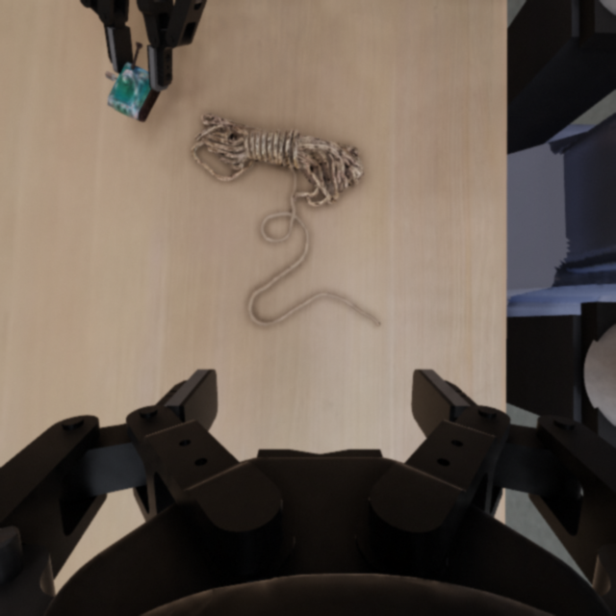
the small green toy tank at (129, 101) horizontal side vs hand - left
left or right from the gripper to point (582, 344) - right
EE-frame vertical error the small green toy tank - 20.3 centimetres up
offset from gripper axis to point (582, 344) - 33.5 centimetres right, 5.2 centimetres down
